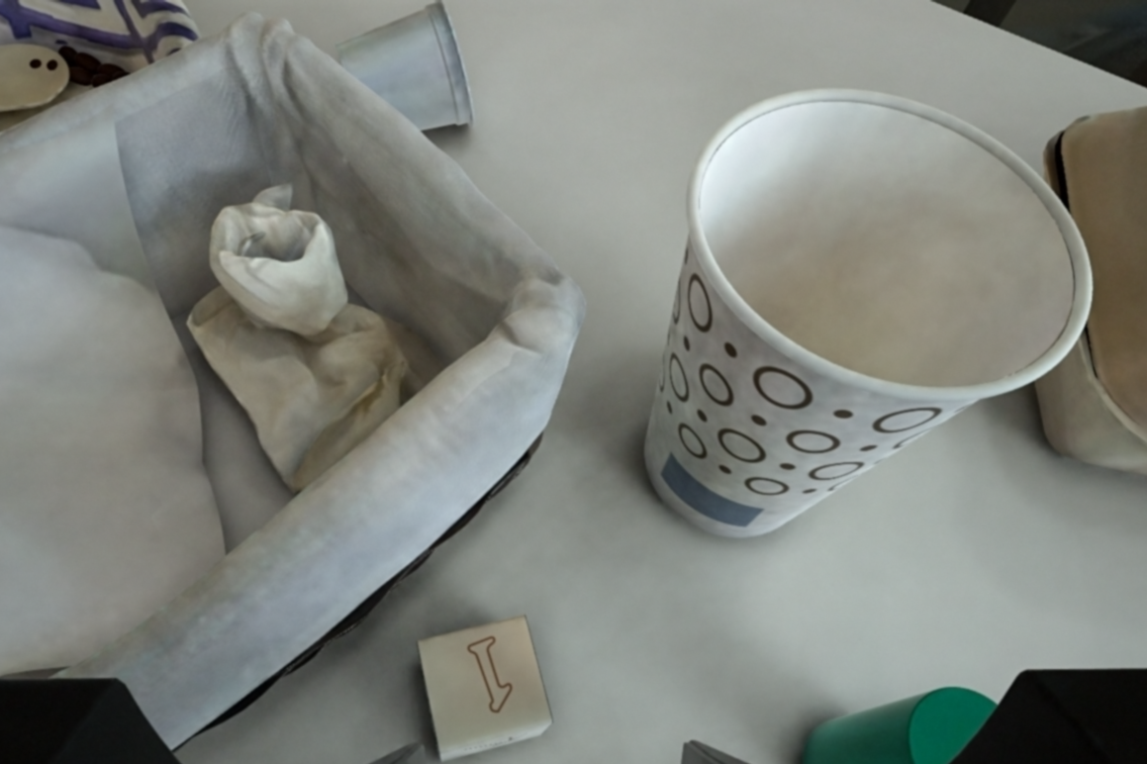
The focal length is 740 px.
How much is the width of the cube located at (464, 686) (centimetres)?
3.0 centimetres
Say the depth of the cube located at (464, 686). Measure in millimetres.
194 millimetres
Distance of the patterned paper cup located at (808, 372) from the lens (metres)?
0.150 metres
